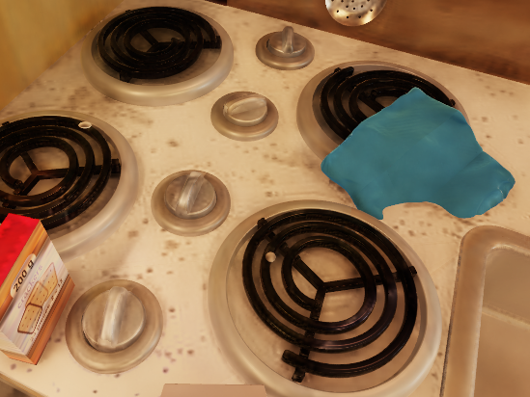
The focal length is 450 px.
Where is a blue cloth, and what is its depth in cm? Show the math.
Pixel: (378, 155)
Endpoints: (368, 117), (464, 218)
Span in the image = sqrt((464 - 368)**2 + (218 - 117)**2) = 139 px
Physical span ~ 9.5 cm
Distance from the camera = focal length * physical span / span in the image = 450 * 9.5 / 139 = 30.8 cm
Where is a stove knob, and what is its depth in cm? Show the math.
Pixel: (106, 315)
Endpoints: (86, 338), (141, 301)
Span in the image = sqrt((141 - 86)**2 + (338 - 301)**2) = 66 px
Physical span ~ 3.4 cm
Distance from the camera = focal length * physical span / span in the image = 450 * 3.4 / 66 = 23.2 cm
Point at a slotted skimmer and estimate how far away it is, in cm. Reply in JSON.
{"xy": [351, 18], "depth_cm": 39.1}
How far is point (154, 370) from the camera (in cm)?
23.9
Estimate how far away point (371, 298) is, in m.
0.246
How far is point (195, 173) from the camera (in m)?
0.297
